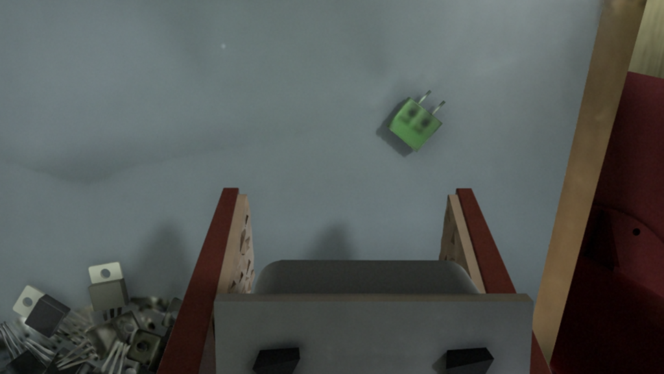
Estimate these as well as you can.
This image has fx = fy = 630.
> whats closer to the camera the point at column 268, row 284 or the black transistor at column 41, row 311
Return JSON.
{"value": "point at column 268, row 284"}
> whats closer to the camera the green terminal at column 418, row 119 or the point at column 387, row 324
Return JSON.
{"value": "point at column 387, row 324"}
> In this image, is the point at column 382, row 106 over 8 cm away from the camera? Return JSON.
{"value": true}
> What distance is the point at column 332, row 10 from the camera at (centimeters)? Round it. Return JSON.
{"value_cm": 19}
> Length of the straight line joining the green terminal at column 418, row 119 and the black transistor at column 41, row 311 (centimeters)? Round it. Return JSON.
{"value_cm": 14}
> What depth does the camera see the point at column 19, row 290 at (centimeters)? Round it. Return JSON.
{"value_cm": 21}
